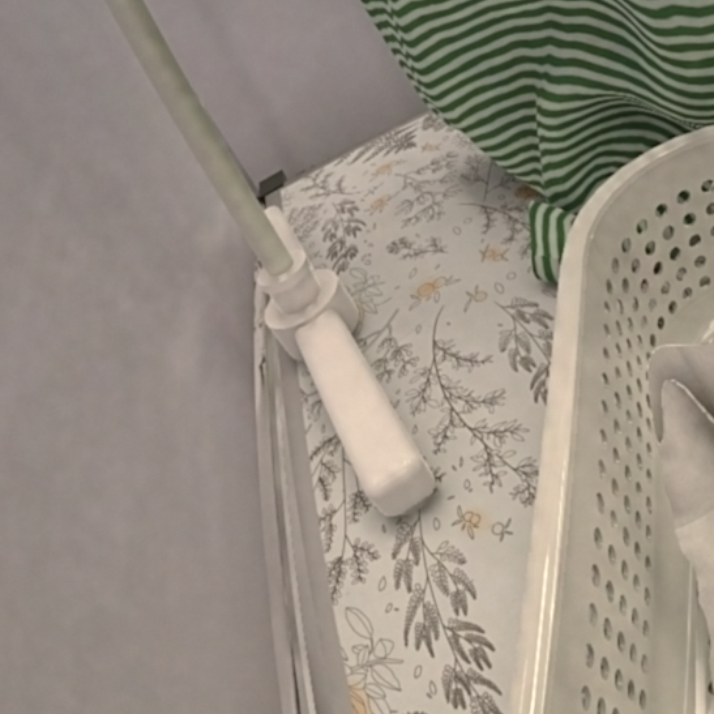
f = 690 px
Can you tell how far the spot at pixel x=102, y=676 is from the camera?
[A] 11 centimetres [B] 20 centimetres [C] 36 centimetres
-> B
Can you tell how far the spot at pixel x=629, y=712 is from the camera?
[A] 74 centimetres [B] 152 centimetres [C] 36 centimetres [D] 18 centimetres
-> D
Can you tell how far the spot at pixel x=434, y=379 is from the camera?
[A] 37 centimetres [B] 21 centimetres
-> A
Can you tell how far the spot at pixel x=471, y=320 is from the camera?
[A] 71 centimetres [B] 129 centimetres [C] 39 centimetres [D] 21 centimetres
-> C
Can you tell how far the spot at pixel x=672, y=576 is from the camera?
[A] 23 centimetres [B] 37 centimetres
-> A
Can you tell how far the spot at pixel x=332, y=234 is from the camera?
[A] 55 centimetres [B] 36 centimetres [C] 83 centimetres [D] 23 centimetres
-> A
